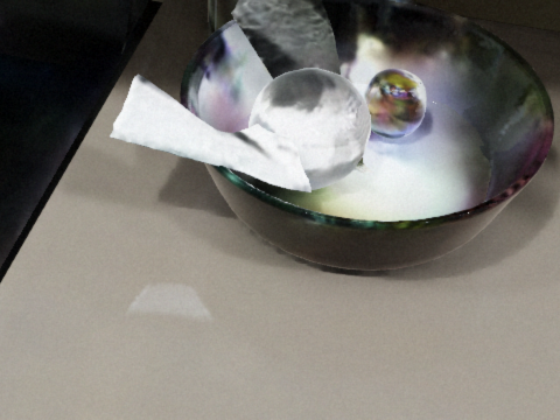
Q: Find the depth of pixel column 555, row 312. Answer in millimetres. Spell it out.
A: four hundred sixty millimetres
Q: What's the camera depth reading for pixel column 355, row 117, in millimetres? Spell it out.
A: four hundred seventy-one millimetres
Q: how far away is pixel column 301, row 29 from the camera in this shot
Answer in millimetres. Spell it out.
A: five hundred one millimetres
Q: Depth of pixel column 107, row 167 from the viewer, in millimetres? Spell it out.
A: five hundred fifteen millimetres
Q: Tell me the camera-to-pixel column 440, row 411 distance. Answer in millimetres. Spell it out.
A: four hundred nineteen millimetres
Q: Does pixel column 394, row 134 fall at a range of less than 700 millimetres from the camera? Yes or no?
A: yes
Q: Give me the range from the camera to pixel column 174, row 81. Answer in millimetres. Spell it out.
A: five hundred sixty-eight millimetres
